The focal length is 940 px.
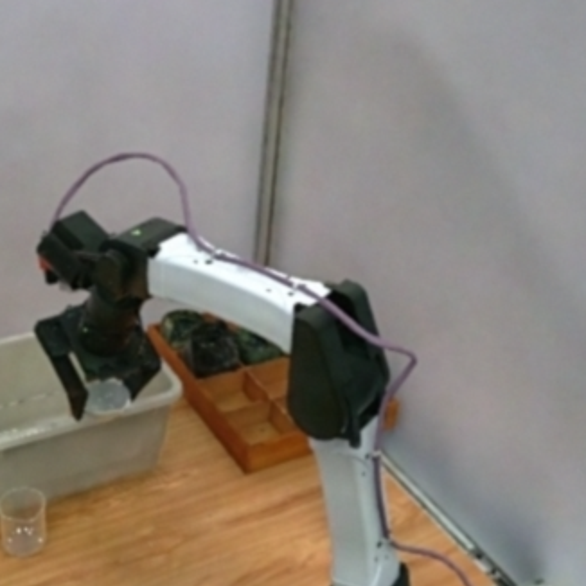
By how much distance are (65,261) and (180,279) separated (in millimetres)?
158

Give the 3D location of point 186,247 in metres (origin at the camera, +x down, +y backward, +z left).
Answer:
(-0.045, -0.939, 0.105)

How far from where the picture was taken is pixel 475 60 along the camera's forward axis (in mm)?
1163

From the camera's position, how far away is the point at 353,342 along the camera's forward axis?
914 mm

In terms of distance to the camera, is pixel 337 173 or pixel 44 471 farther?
pixel 337 173

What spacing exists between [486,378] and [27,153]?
72.5 cm

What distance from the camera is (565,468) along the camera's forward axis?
1.16 m

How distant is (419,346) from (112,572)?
531 mm

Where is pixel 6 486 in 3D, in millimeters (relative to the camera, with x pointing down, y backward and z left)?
(242, -1191, 358)

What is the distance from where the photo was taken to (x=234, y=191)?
160.9 centimetres

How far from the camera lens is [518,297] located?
46.24 inches

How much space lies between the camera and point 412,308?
137.1 cm

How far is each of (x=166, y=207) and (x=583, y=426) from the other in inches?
30.14

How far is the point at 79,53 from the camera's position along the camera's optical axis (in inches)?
53.22

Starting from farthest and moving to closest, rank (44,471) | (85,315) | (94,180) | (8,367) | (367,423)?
1. (94,180)
2. (8,367)
3. (44,471)
4. (85,315)
5. (367,423)

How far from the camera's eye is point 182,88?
4.804 feet
